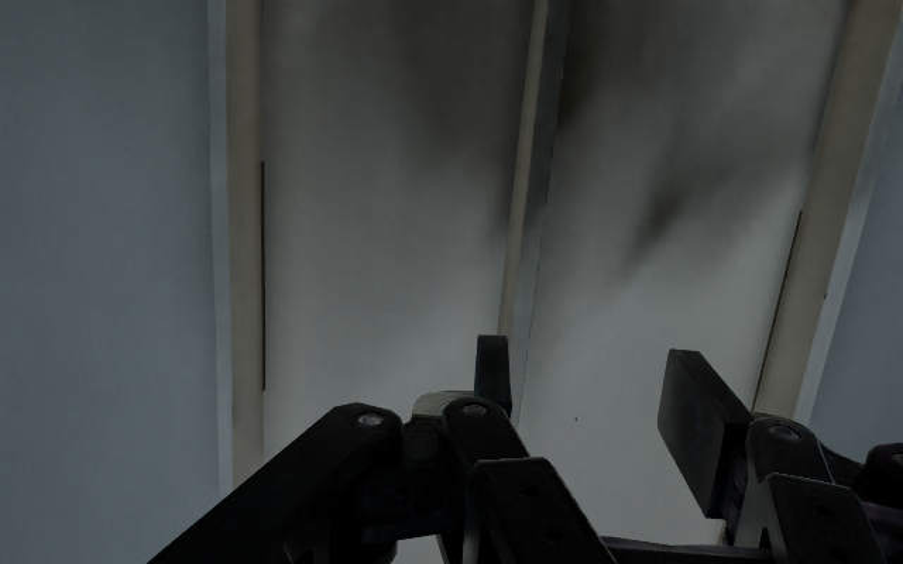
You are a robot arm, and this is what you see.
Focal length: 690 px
1. What distance is the spot at pixel x=477, y=178 from the robot's fingertips? Answer in a sentence.
The separation between the fingertips and the spot at pixel x=477, y=178 measures 3.0 inches.
2. I'd like to know the vertical offset, gripper frame, from my fingers' line to the spot at pixel x=742, y=265. Answer in a sentence.
In end-effector coordinates, the vertical delta from the gripper's pointing axis to the spot at pixel x=742, y=265 is 0.4 inches up.
3. how far should the hand go to the side and up or down to be in front of the spot at pixel x=459, y=196
Answer in a sentence.
To point right at the spot at pixel x=459, y=196, I need to shift 1.2 inches left and 1.3 inches up.
4. How far forward, along the gripper's axis, is the spot at pixel x=459, y=196 from the tips of the jaws? Answer in a sentence.
Moving straight along its axis, the tool tip reaches the level of the spot at pixel x=459, y=196 after 2.4 inches.
5. How much more must the gripper move forward for its fingers to be level with the spot at pixel x=742, y=265? Answer in a sentence.
To be level with the spot at pixel x=742, y=265, the gripper must still advance 2.3 inches.
